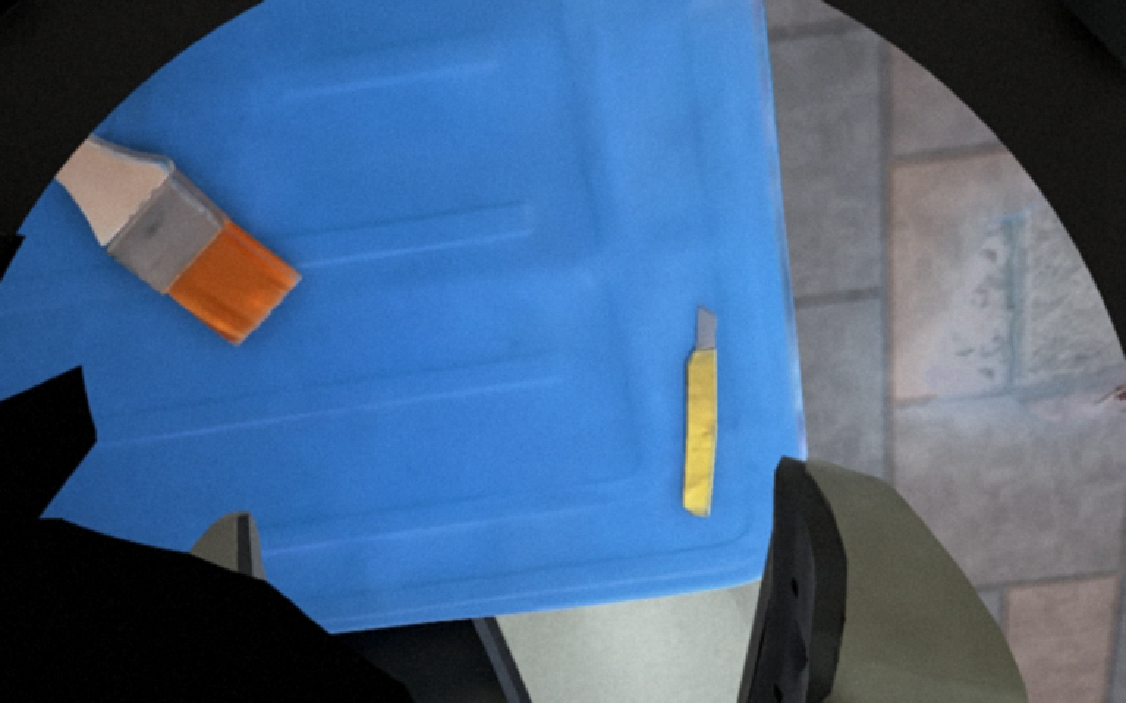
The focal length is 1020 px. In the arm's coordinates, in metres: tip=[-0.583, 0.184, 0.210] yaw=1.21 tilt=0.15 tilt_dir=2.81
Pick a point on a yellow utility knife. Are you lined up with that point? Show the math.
Yellow utility knife: at (704, 397)
Going straight down, the gripper lands at: (539, 172)
Gap right in the image ≈ 0.052 m
Gap up in the image ≈ -0.072 m
Image right, in the arm's axes = (cos(yaw), sin(yaw)) = (cos(1.21), sin(1.21)) = (0.353, 0.936)
Image up, in the arm's axes = (-sin(yaw), cos(yaw)) = (-0.936, 0.353)
Move = gap right * image right + gap up * image up = 0.052 * (0.353, 0.936) + (-0.072) * (-0.936, 0.353) = (0.086, 0.023) m
New position = tip + move = (-0.583, 0.184) + (0.086, 0.023) = (-0.497, 0.207) m
Distance to move = sqrt(0.086^2 + 0.023^2) = 0.089 m
Lined up (within 0.02 m)? 0.089 >= 0.02, so no
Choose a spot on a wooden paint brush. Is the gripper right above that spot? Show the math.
Wooden paint brush: at (189, 259)
Going straight down, the gripper lands at: (539, 172)
Gap right in the image ≈ -0.102 m
Gap up in the image ≈ -0.025 m
Image right, in the arm's axes = (cos(yaw), sin(yaw)) = (cos(1.21), sin(1.21)) = (0.353, 0.936)
Image up, in the arm's axes = (-sin(yaw), cos(yaw)) = (-0.936, 0.353)
Move = gap right * image right + gap up * image up = -0.102 * (0.353, 0.936) + (-0.025) * (-0.936, 0.353) = (-0.013, -0.104) m
New position = tip + move = (-0.583, 0.184) + (-0.013, -0.104) = (-0.596, 0.080) m
Distance to move = sqrt((-0.013)^2 + (-0.104)^2) = 0.105 m
Lined up (within 0.02 m)? 0.105 >= 0.02, so no
